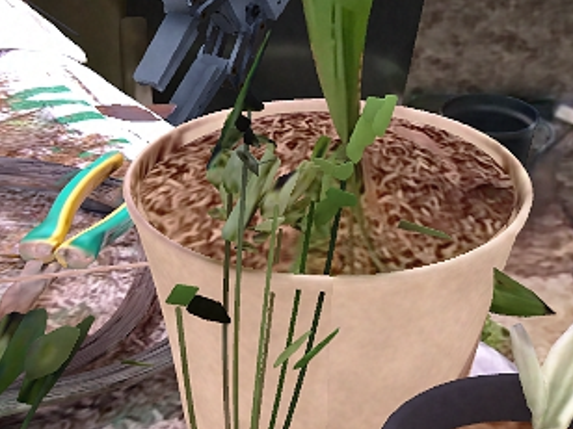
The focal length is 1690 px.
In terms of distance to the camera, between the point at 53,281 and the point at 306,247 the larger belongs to the point at 53,281.
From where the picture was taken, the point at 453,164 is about 32.2 in away.
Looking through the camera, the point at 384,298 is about 28.6 in away.
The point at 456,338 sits 30.4 in from the camera.
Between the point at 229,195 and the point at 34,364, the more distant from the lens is the point at 229,195.
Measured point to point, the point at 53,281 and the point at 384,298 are 12.5 in apart.
